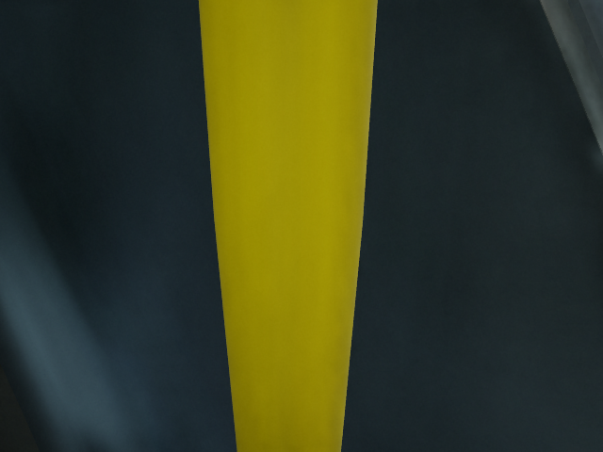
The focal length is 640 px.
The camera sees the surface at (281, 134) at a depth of 6.3 cm.
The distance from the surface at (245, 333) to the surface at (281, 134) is 2.6 cm.
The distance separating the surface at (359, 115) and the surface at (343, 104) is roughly 0.3 cm.
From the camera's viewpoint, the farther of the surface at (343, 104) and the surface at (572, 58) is the surface at (572, 58).
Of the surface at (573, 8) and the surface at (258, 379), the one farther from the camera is the surface at (573, 8).
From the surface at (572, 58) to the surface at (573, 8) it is 1.8 cm.
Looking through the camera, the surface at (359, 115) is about 6.6 cm away.
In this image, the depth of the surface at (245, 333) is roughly 7.7 cm.
